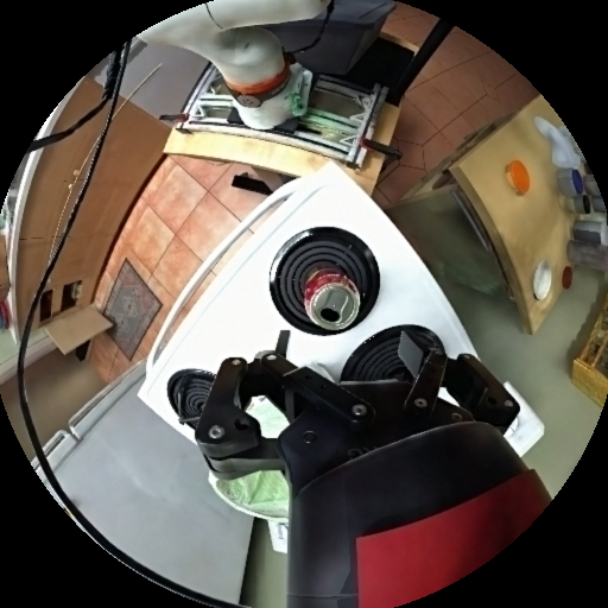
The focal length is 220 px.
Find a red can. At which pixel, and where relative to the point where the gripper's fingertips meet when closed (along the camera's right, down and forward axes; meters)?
(330, 283), offset (-0.003, -0.047, 0.065)

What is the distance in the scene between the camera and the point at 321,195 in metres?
0.33

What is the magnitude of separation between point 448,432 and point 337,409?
4.2 centimetres

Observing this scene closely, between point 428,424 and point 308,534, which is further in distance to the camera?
point 428,424

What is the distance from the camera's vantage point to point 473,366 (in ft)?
0.31

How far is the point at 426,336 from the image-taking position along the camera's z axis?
0.39 meters

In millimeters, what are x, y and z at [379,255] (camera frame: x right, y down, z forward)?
(128, -82, 351)

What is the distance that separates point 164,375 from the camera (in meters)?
0.44

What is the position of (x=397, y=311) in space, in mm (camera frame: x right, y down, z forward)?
(172, 14, 378)

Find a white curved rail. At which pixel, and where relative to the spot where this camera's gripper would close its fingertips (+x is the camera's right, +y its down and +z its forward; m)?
(266, 206), offset (-0.105, -0.214, 0.219)

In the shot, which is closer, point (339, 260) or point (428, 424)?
point (428, 424)

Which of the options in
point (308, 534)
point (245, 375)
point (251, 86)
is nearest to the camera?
point (308, 534)

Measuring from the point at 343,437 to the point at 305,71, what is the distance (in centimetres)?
66.9

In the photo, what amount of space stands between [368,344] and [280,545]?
65.5cm

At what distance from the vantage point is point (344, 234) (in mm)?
339

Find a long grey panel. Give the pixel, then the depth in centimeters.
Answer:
(130, 382), 64.3 centimeters

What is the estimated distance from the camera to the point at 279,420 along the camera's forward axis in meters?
0.23

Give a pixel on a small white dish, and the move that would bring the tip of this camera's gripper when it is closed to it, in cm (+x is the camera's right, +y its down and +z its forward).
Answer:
(545, 274), offset (63.3, -10.4, 15.9)

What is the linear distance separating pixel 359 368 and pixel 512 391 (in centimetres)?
34.3

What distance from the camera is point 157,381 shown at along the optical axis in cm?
45.0

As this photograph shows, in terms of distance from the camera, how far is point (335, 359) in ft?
1.34
